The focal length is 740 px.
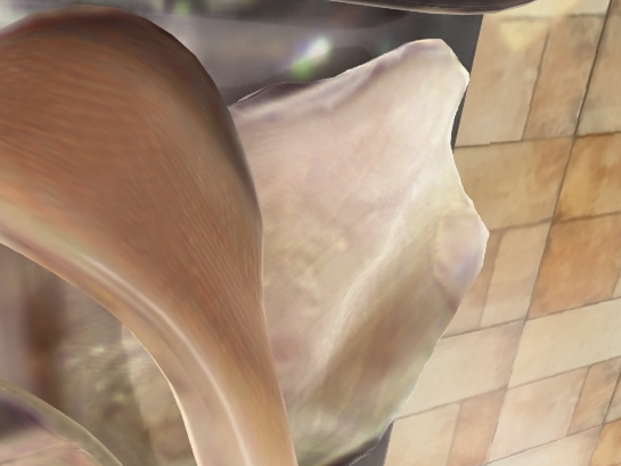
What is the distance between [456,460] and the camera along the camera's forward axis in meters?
1.929

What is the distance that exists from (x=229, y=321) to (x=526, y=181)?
1.616m

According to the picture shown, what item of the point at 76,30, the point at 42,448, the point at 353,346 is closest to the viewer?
the point at 76,30

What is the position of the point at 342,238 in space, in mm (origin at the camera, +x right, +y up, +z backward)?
(7, -1, -161)

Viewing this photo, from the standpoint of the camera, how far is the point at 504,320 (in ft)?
5.856

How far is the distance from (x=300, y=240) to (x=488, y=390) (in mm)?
1815

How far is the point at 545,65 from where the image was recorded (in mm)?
1512

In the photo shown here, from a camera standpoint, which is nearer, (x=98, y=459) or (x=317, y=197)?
(x=98, y=459)

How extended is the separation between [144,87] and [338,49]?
8.4 centimetres

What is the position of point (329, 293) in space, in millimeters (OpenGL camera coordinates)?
(4, -13, -164)

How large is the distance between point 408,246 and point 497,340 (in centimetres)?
169.5

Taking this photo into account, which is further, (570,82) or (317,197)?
(570,82)

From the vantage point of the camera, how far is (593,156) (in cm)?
170.1

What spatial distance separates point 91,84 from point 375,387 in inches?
4.72

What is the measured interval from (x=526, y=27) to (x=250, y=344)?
147.7cm

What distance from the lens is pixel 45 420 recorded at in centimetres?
12.2

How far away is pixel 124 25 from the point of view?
0.099m

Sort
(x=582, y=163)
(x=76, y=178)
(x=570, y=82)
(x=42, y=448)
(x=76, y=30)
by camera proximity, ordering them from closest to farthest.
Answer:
(x=76, y=178) → (x=76, y=30) → (x=42, y=448) → (x=570, y=82) → (x=582, y=163)

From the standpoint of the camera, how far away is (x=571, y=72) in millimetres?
1557

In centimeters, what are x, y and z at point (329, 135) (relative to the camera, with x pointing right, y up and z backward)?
(0.4, 1.9, -15.0)

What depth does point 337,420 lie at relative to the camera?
7.01 inches

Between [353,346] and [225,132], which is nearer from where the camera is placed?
[225,132]

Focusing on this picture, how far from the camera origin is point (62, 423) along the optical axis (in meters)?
0.123
